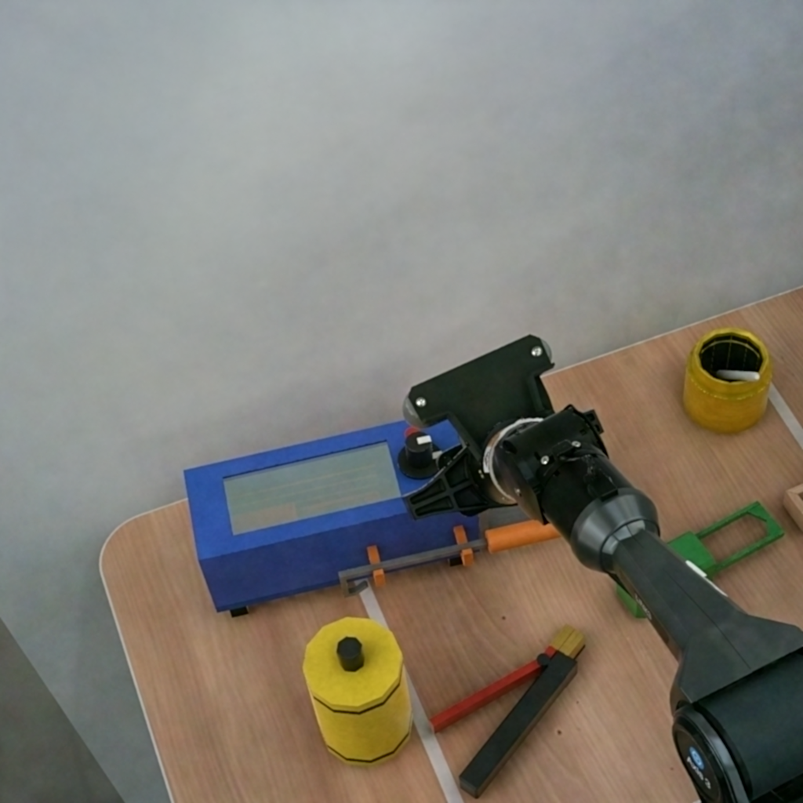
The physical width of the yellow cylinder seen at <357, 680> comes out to 0.08 metres.
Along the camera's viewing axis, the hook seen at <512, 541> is 1.33 metres out.
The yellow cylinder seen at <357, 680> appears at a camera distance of 1.23 metres.
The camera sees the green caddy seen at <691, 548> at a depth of 1.37 metres.
